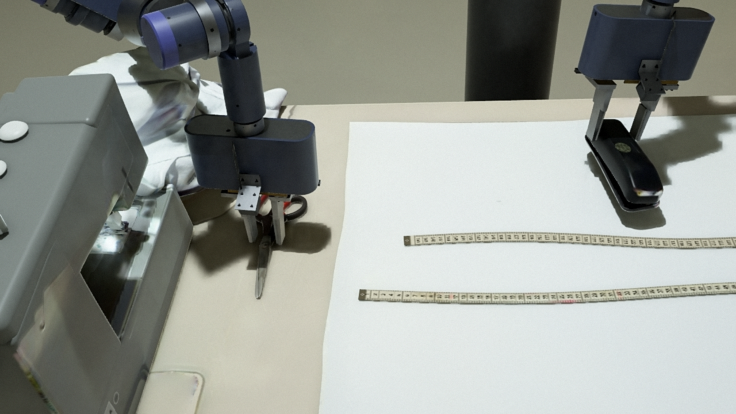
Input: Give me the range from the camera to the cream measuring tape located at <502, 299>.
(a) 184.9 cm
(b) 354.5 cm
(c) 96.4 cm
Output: c
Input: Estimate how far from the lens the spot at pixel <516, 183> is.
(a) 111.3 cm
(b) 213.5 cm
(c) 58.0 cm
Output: a
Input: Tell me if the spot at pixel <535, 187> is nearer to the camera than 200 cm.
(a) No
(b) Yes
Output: b
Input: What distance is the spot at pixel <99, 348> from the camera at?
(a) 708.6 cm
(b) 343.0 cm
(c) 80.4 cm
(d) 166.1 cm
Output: c
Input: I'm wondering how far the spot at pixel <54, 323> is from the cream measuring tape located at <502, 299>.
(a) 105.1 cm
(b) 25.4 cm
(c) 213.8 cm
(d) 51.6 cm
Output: d
